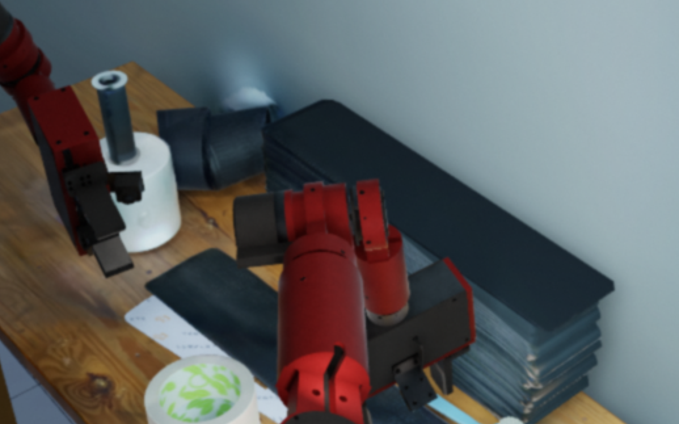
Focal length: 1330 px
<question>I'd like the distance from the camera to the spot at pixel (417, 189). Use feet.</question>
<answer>4.7</answer>
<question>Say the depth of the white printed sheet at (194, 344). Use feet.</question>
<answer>4.9</answer>
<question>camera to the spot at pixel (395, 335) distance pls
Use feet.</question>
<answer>3.8</answer>
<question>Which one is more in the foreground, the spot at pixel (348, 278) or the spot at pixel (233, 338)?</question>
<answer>spot at pixel (348, 278)</answer>
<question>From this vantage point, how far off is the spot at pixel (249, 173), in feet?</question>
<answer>5.6</answer>
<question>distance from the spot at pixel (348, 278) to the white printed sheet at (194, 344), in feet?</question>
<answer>1.8</answer>
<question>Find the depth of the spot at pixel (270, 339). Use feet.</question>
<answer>4.9</answer>
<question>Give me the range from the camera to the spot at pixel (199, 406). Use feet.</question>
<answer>4.5</answer>
